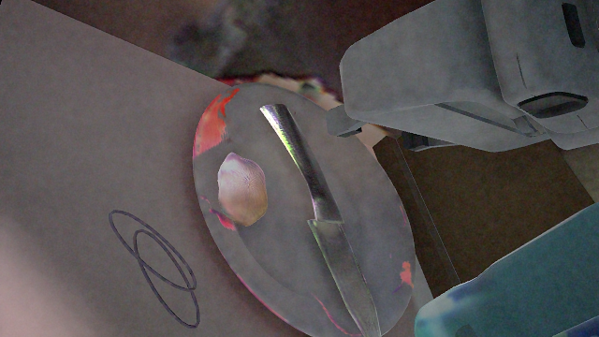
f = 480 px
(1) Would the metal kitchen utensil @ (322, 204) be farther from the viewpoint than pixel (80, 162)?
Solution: Yes.
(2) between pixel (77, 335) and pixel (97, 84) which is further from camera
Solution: The farther one is pixel (97, 84).
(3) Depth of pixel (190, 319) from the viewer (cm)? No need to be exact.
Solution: It's about 26 cm away.
